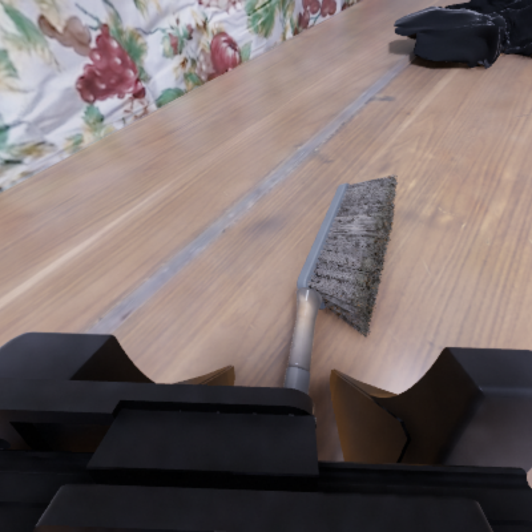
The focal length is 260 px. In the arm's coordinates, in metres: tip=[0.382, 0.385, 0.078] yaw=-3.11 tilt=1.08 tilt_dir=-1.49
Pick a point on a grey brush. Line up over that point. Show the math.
Grey brush: at (337, 274)
Going straight down, the gripper lands at: (285, 380)
Gap right in the picture ≈ 0.037 m
Gap up in the picture ≈ 0.064 m
Picture right, in the arm's axes = (cos(yaw), sin(yaw)) = (cos(-3.11), sin(-3.11)) = (-1.000, -0.032)
Picture up, in the arm's axes = (-sin(yaw), cos(yaw)) = (0.032, -1.000)
Move = gap right × picture right + gap up × picture up = 0.037 × (-1.000, -0.032) + 0.064 × (0.032, -1.000) = (-0.035, -0.065) m
Target = tip + move = (0.382, 0.385) + (-0.035, -0.065) = (0.347, 0.320) m
Distance to move = √((-0.035)² + (-0.065)²) = 0.074 m
Lined up before moving (within 0.02 m)? 0.074 ≥ 0.02, so no
